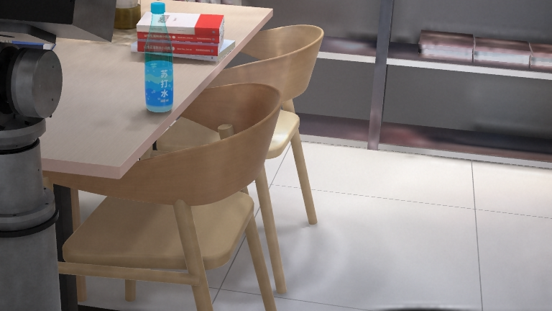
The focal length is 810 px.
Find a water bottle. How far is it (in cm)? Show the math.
Pixel: (161, 86)
Edges: (158, 14), (158, 112)
Span in the image = 112 - 14 = 98 px
Actual span ~ 20.4 cm
Depth = focal length * actual span / span in the image = 810 * 20.4 / 98 = 168.6 cm
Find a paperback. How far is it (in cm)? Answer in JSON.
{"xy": [214, 38], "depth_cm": 205.4}
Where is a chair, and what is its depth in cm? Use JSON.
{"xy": [159, 218], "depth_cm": 194.1}
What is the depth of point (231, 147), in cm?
165.7
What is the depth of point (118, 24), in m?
2.34
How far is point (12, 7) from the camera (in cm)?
118.8
